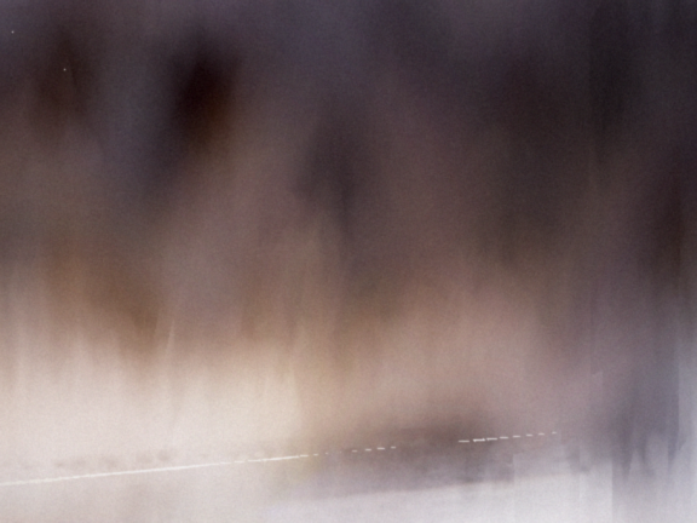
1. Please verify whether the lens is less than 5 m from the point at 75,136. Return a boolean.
True
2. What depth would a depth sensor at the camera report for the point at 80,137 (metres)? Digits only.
2.98
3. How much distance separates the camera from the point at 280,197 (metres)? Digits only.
3.03
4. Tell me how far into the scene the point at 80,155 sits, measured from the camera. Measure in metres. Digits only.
2.99
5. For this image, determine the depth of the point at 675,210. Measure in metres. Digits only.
3.09
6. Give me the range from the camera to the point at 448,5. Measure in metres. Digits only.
3.01
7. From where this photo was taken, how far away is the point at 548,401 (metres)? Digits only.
3.11
